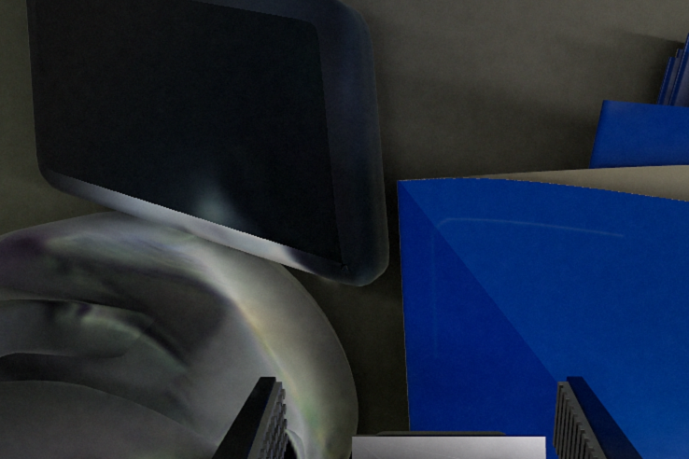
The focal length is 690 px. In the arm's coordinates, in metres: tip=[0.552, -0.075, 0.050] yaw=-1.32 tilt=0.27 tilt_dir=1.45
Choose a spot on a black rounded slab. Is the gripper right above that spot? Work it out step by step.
Black rounded slab: at (147, 67)
Where the gripper would land: (442, 353)
Error right in the picture ≈ -0.135 m
Error up in the picture ≈ 0.107 m
Picture right, in the arm's axes = (cos(yaw), sin(yaw)) = (cos(-1.32), sin(-1.32)) = (0.248, -0.969)
Picture up, in the arm's axes = (-sin(yaw), cos(yaw)) = (0.969, 0.248)
Move = error right × picture right + error up × picture up = -0.135 × (0.248, -0.969) + 0.107 × (0.969, 0.248) = (0.070, 0.157) m
Goal = tip + move = (0.552, -0.075) + (0.070, 0.157) = (0.622, 0.082) m
Length of the move = √(0.070² + 0.157²) = 0.172 m
Lined up (within 0.02 m)? 0.172 ≥ 0.02, so no
